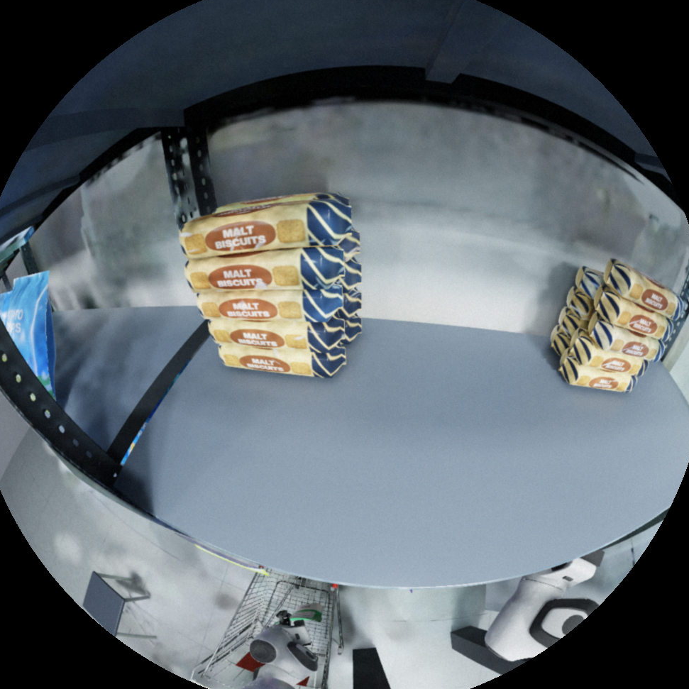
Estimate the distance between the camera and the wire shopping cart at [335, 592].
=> ~62.5 centimetres
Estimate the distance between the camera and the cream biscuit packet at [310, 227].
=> ~20.8 centimetres
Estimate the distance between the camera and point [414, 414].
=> ~28.8 centimetres
